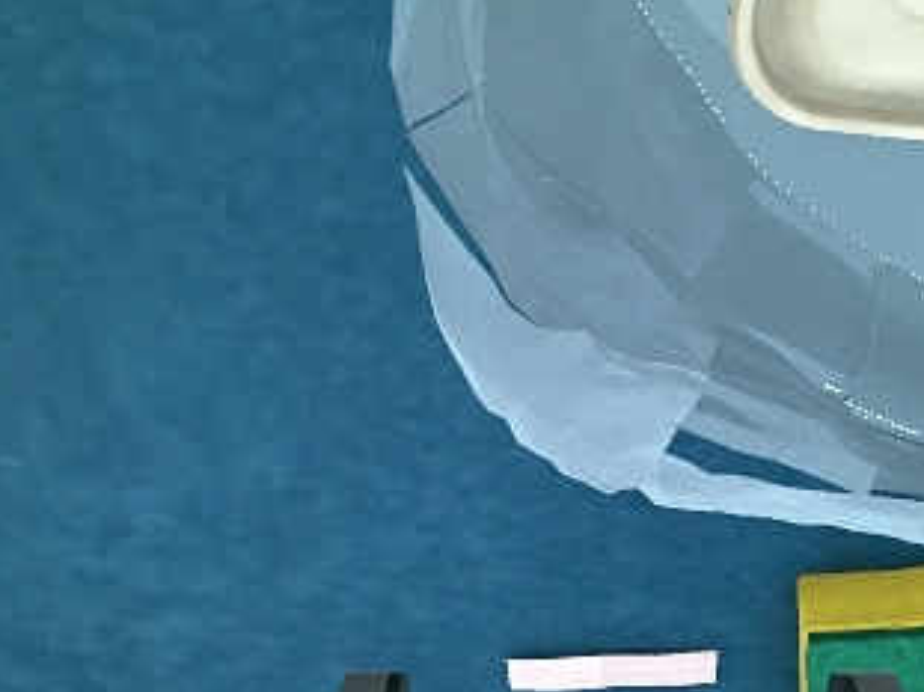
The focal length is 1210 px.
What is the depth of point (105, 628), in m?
0.442
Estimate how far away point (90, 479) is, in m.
0.396
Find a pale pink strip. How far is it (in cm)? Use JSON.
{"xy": [669, 675], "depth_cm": 44.7}
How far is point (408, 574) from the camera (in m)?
0.421
